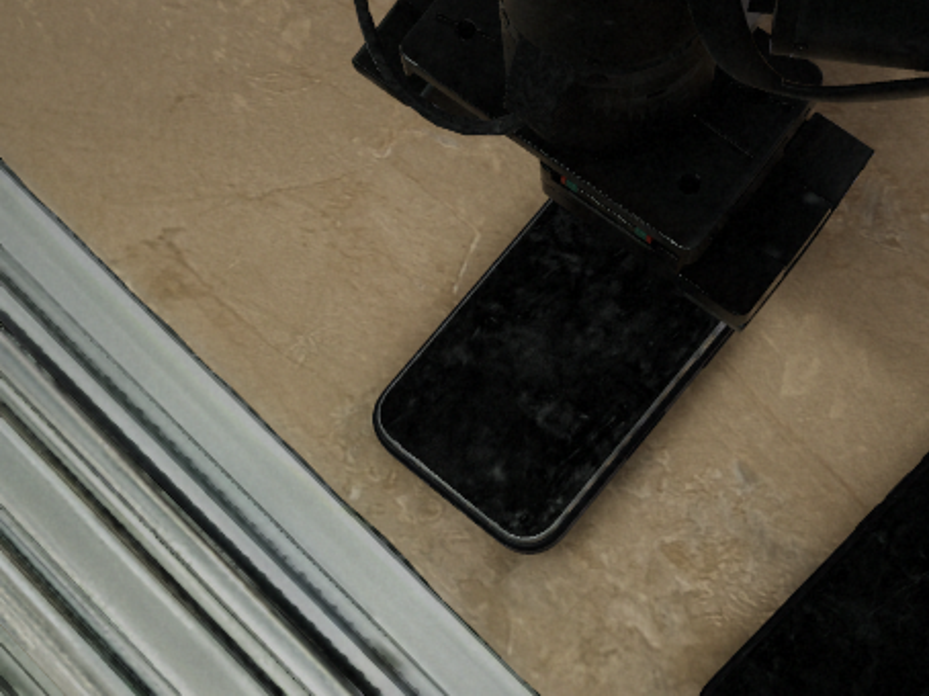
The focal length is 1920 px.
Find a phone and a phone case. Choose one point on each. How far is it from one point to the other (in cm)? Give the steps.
Phone: at (526, 445), depth ≈ 61.6 cm
Phone case: at (582, 508), depth ≈ 61.4 cm
Offset across the image ≈ 2.7 cm
Depth offset = 61.6 - 61.4 = 0.2 cm
Distance = √(offset across the image² + depth offset²) = √(2.7² + 0.2²) = 2.7 cm
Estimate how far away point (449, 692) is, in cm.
62.9
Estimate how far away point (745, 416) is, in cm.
63.2
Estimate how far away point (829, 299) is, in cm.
64.2
